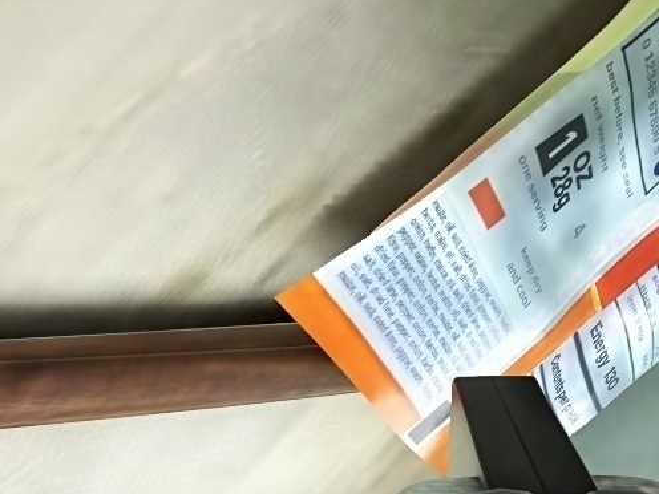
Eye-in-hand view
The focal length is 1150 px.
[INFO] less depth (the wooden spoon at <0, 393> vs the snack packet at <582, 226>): the wooden spoon
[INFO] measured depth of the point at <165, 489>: 0.260 m
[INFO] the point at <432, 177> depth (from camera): 0.240 m
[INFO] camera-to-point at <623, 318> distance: 0.266 m
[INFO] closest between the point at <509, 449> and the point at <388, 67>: the point at <509, 449>
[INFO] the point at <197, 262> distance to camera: 0.217 m
